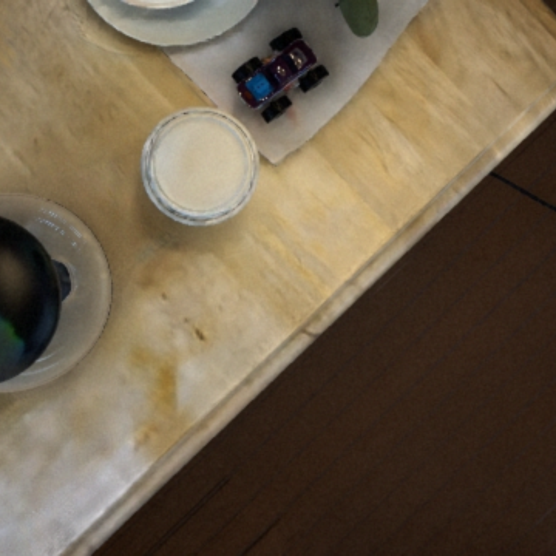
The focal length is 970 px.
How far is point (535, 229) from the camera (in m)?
1.766
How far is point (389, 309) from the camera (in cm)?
176.1
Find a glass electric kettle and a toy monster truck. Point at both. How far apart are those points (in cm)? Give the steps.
Glass electric kettle: pixel (8, 255), depth ≈ 62.3 cm
Toy monster truck: pixel (275, 68), depth ≈ 78.8 cm
Difference across the image ≈ 23.6 cm
Depth difference = 78.8 - 62.3 = 16.5 cm
Straight-line distance = √(difference across the image² + depth difference²) = √(23.6² + 16.5²) = 28.8 cm
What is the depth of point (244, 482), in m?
1.761
